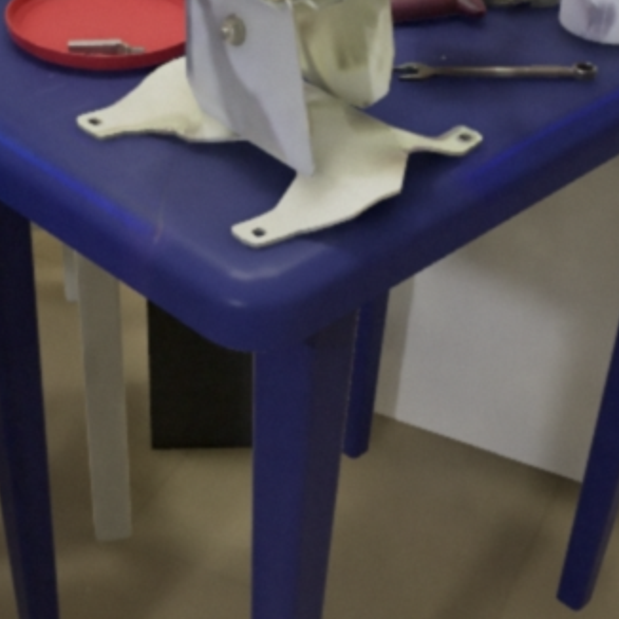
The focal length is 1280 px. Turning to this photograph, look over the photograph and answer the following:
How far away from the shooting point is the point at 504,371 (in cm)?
151.5

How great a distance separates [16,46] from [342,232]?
11.20 inches

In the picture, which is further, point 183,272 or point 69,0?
point 69,0

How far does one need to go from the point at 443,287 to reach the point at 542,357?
140 millimetres

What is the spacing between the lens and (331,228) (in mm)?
664

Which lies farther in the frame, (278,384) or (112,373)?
(112,373)

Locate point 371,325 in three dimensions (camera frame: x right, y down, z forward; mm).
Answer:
(69, 18, 1442)

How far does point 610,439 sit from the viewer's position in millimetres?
1245

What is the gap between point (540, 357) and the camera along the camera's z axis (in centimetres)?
148.2

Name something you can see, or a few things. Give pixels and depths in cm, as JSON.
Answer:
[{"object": "white metal bracket", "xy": [238, 71], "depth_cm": 68.5}, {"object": "silver combination spanner", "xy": [585, 73], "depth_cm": 81.4}]

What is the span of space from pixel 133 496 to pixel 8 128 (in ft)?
2.706

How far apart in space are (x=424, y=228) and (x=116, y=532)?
2.745ft

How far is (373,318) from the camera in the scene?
1.436 metres

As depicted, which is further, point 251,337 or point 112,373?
point 112,373

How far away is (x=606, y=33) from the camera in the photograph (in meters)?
0.858

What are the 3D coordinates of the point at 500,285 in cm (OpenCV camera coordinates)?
(21.6, -2.7, 145.4)

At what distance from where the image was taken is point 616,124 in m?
0.800

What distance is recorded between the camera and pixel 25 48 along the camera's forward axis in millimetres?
803
